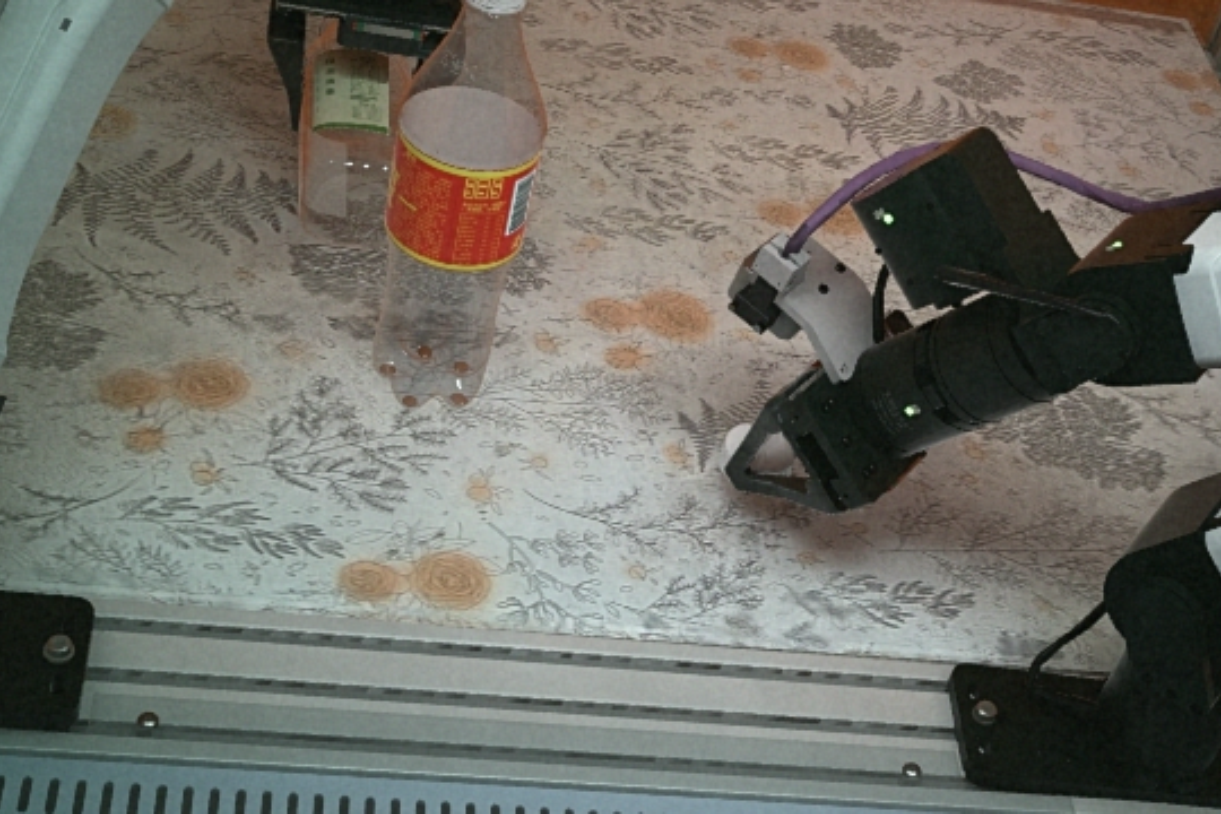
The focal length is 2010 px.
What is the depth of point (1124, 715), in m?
0.966
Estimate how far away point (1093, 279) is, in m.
0.860
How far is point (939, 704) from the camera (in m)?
0.995
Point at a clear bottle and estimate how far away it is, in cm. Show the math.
Position in the image: (430, 319)
Edge pixels: (388, 194), (528, 212)
Apparent size = √((528 − 388)² + (212 − 194)²) = 141 px
Actual size ≈ 7.0 cm
Depth = focal length × actual size / apparent size = 2010 × 7.0 / 141 = 99.8 cm
